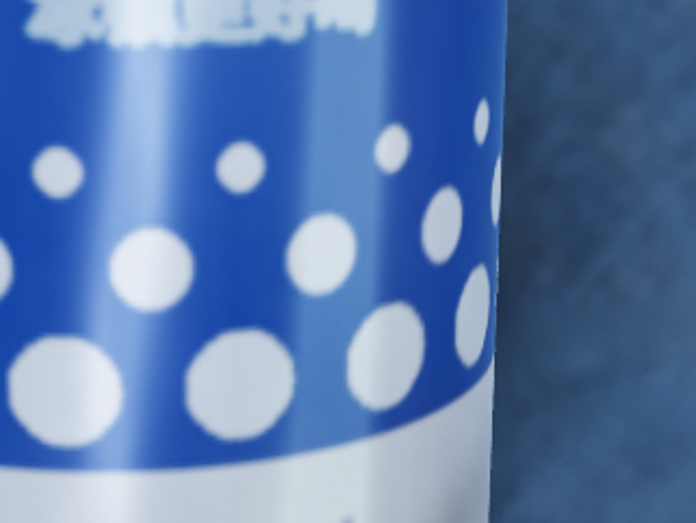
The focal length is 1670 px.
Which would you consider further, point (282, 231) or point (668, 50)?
point (668, 50)

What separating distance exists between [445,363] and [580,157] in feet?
0.19

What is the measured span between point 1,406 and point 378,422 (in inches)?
1.12

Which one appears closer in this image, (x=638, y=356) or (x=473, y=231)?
(x=473, y=231)

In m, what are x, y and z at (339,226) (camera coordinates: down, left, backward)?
(-0.003, 0.001, -0.120)

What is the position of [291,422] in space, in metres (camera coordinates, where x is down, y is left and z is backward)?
(0.012, 0.004, -0.122)

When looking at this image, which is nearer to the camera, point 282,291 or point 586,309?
point 282,291

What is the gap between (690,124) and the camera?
0.18 m

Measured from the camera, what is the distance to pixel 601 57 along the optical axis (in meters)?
0.18

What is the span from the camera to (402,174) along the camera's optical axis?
0.12 meters

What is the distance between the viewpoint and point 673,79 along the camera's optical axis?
0.598 feet

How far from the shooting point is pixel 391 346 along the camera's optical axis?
12.6 centimetres

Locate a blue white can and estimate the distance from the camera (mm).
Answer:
(226, 96), 114 mm

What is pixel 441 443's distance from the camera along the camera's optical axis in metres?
0.13

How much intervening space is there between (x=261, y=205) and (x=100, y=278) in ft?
0.04

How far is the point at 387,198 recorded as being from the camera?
123 mm

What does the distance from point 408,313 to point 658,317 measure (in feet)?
0.23

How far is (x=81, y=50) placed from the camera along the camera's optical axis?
0.364 ft
